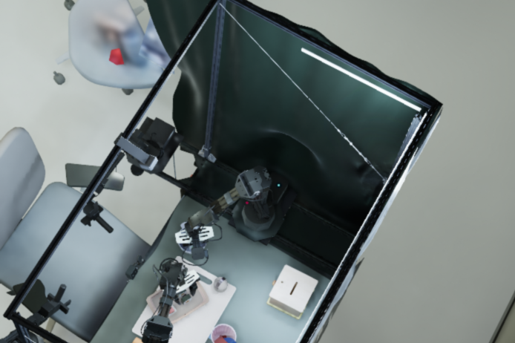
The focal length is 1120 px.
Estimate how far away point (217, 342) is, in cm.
441.1
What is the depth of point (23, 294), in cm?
313.5
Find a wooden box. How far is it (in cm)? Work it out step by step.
Location: (294, 294)
Edge pixels: (281, 310), (300, 271)
Apparent size = √((300 − 281)² + (310 − 271)²) = 43 px
Physical size ≈ 18.3 cm
Distance from the camera = focal length × physical size ÷ apparent size = 1120 × 18.3 ÷ 43 = 476.7 cm
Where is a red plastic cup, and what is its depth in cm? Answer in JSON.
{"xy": [220, 329], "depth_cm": 443.6}
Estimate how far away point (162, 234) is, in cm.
458.9
